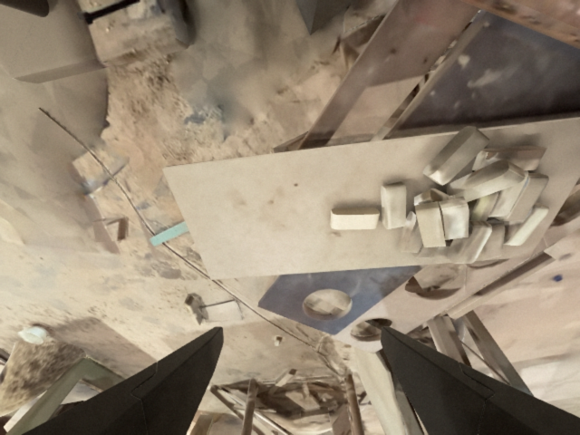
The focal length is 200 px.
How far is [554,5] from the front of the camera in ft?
0.541

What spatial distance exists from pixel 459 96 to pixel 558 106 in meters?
0.115

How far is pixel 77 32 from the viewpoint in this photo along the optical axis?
51.6cm

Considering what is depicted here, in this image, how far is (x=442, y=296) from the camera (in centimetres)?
40.5

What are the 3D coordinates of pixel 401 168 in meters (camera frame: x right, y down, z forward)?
(0.139, -0.062, 0.251)

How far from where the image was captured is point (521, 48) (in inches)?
7.93

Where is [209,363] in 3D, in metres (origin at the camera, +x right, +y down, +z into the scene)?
(-0.037, 0.067, 0.092)

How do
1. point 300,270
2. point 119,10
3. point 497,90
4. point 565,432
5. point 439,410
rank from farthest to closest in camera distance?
point 119,10
point 300,270
point 497,90
point 439,410
point 565,432

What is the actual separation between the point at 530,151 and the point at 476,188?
6.3cm

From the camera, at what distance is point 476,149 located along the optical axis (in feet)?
0.715

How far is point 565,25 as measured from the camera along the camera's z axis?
17.4cm

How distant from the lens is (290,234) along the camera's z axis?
30.5 centimetres

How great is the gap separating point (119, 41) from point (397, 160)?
0.751 m

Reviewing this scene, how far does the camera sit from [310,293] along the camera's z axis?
0.392m

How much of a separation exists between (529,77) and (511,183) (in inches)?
4.55

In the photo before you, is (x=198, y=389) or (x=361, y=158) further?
(x=361, y=158)

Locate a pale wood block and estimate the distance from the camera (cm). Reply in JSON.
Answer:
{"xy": [339, 217], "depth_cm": 26.5}
